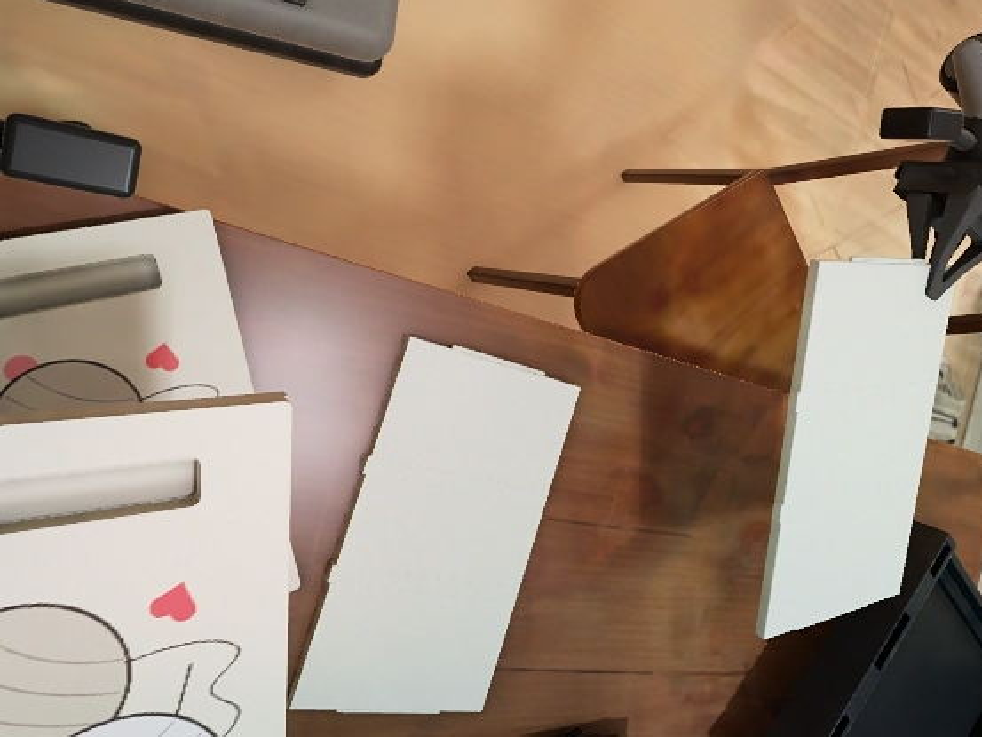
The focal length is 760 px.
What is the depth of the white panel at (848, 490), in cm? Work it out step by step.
Actual size ≈ 28.9 cm
Edges: (830, 617), (884, 257)
Apparent size = √((884 - 830)² + (617 - 257)²) = 364 px
Depth = focal length × actual size / apparent size = 760 × 28.9 / 364 = 60.3 cm
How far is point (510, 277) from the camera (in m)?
1.268
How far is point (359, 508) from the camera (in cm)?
57.4
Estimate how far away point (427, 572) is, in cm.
60.8
